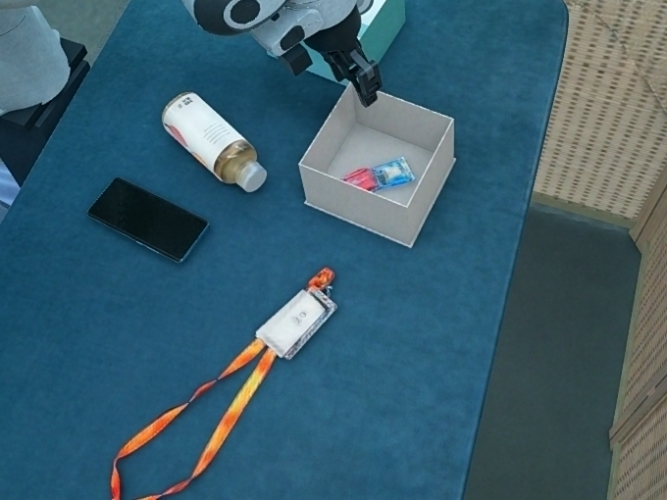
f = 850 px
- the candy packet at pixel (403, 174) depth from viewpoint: 121.0 centimeters.
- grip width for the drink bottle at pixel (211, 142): 6.6 centimeters.
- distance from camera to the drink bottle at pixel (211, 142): 118.7 centimeters.
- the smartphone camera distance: 117.9 centimeters.
